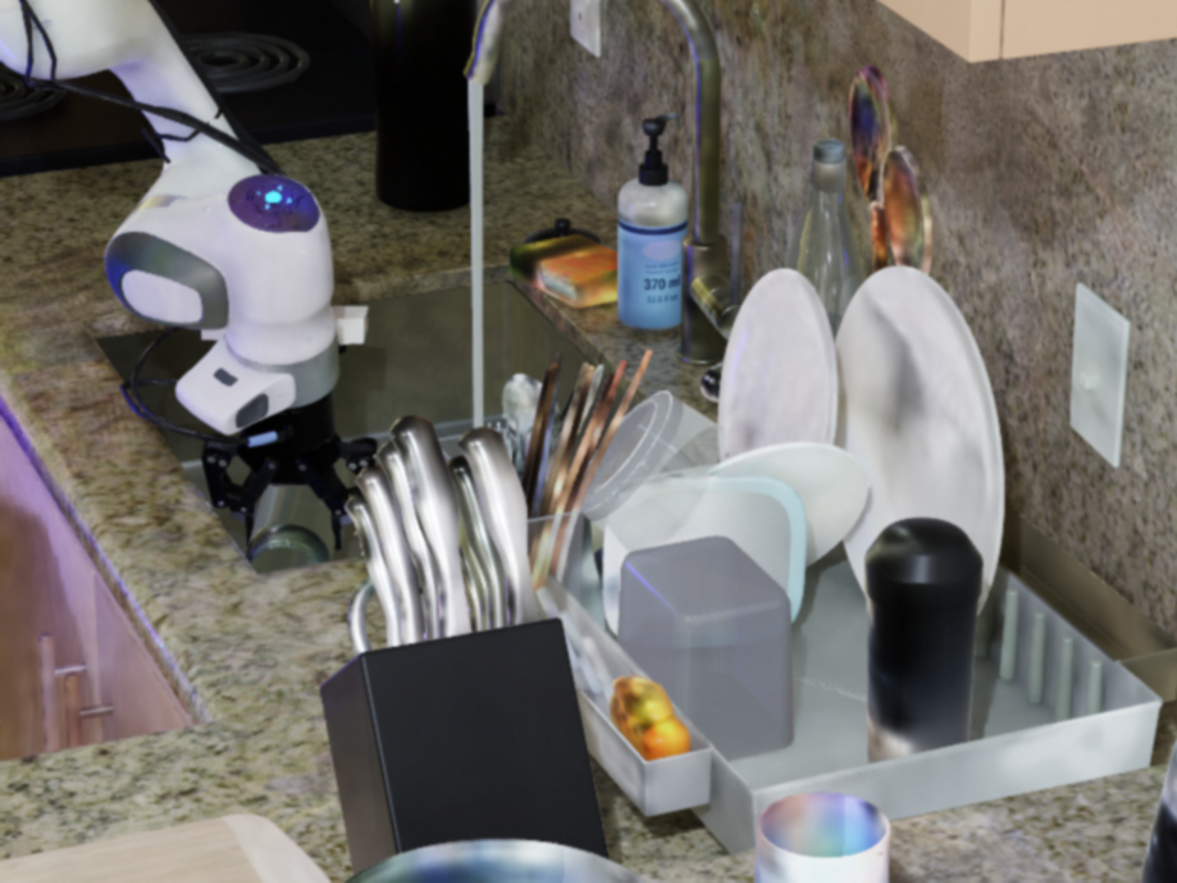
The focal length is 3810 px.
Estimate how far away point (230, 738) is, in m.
2.585
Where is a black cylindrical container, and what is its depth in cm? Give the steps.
Location: (915, 580)
Edge pixels: (867, 640), (975, 640)
Span in the image = 975 - 867 = 108 px
Physical span: about 6.8 cm
Distance from the camera = focal length * physical span / span in the image = 3810 * 6.8 / 108 = 239.9 cm
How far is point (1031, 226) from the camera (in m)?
2.728
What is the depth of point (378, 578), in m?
2.343
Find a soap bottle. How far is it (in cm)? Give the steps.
Location: (647, 229)
Edge pixels: (653, 186), (653, 332)
Span in the image = 332 - 186 = 146 px
Physical span: about 12.9 cm
Distance from the camera = focal length * physical span / span in the image = 3810 * 12.9 / 146 = 336.6 cm
